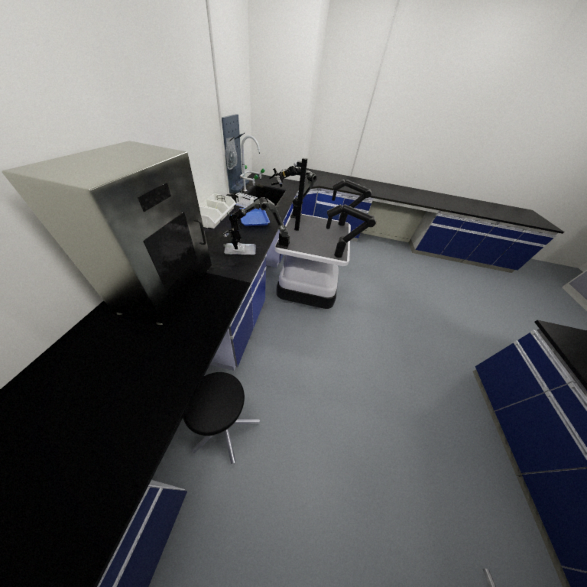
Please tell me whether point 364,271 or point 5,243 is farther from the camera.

Point 364,271.

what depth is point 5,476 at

71.4 cm.

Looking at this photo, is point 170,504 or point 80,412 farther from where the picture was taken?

Point 170,504.

